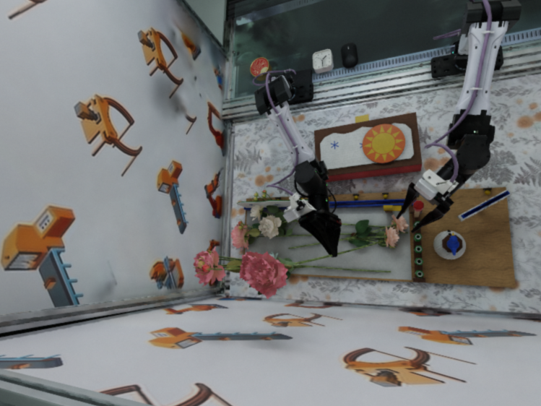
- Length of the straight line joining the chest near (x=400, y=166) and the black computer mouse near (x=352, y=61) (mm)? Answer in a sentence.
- The distance separating the chest near (x=400, y=166) and the black computer mouse near (x=352, y=61) is roughly 461 millimeters.
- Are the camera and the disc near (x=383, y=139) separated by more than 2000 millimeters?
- No
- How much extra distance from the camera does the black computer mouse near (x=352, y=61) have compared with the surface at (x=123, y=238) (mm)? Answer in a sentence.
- Measured from the camera, the black computer mouse near (x=352, y=61) sits behind the surface at (x=123, y=238) by 290 millimeters.
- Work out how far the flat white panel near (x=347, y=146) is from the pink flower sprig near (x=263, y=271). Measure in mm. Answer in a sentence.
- The flat white panel near (x=347, y=146) and the pink flower sprig near (x=263, y=271) sit about 647 millimeters from each other.
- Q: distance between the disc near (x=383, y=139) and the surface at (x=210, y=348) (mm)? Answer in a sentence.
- The estimated distance from the surface at (x=210, y=348) to the disc near (x=383, y=139) is 793 millimeters.
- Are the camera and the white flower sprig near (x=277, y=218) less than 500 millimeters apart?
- No
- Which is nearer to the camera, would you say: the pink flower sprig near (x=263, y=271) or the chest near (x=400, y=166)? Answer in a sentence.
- The nearer to the camera, of the pink flower sprig near (x=263, y=271) and the chest near (x=400, y=166), is the pink flower sprig.
